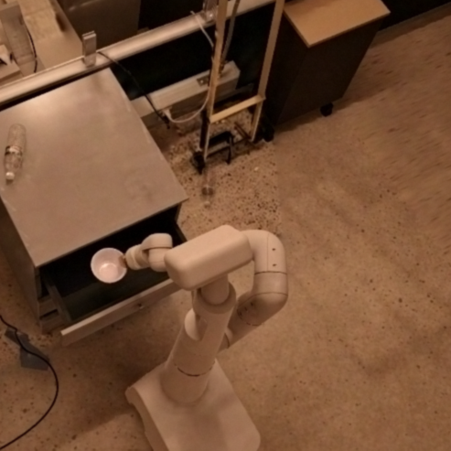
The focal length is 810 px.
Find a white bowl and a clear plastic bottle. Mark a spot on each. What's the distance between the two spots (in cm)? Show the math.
White bowl: at (107, 267), depth ≈ 287.2 cm
Clear plastic bottle: at (14, 143), depth ≈ 288.7 cm
Difference in the image plane ≈ 55.6 cm
Depth difference = 288.7 - 287.2 = 1.5 cm
Total distance = √(difference in the image plane² + depth difference²) = √(55.6² + 1.5²) = 55.6 cm
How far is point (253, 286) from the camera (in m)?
2.44
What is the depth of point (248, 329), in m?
2.66
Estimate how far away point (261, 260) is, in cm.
243.8
